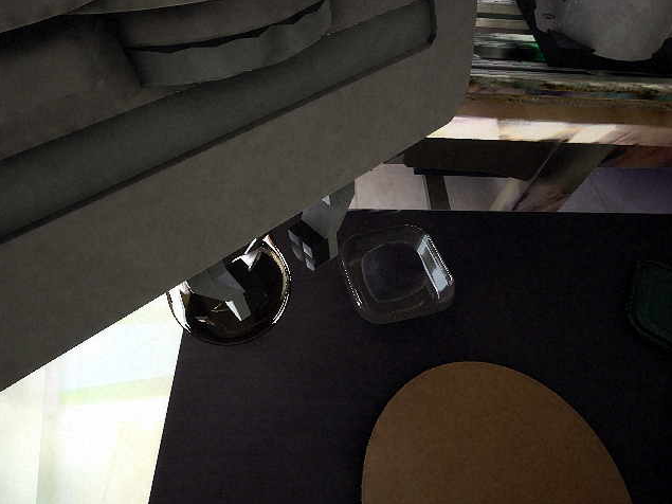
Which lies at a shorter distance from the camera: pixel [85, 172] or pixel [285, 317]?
Pixel [85, 172].
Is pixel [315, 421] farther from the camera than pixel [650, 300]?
Nope.
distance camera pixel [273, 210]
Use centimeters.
12.4cm.
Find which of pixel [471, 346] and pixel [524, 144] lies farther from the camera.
Pixel [524, 144].
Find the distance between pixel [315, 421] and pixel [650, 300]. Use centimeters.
32.0cm.
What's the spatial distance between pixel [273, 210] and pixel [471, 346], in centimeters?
25.4cm.
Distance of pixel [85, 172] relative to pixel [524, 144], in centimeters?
60.2cm.
